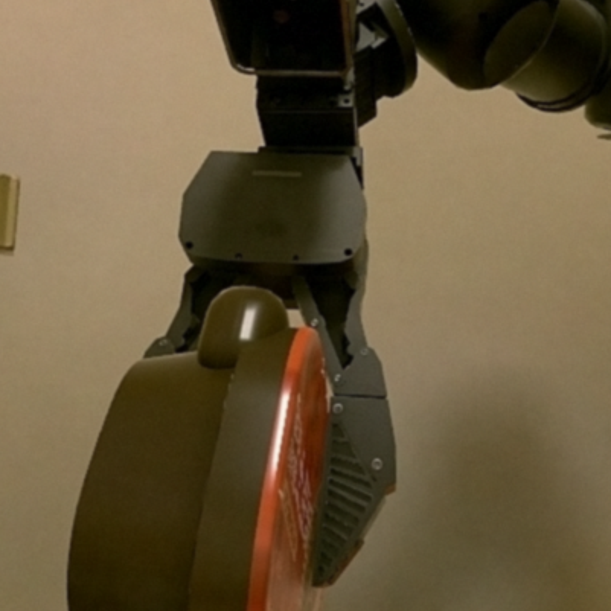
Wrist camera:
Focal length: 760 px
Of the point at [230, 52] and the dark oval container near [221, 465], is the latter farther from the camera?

No

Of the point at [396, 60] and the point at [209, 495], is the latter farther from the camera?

No

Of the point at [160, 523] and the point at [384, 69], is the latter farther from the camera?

Yes

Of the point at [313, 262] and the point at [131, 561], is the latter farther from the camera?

No

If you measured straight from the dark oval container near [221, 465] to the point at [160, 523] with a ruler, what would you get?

Approximately 21 millimeters

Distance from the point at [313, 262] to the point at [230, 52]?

Approximately 89 millimeters

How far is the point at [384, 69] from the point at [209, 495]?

Approximately 277 millimeters

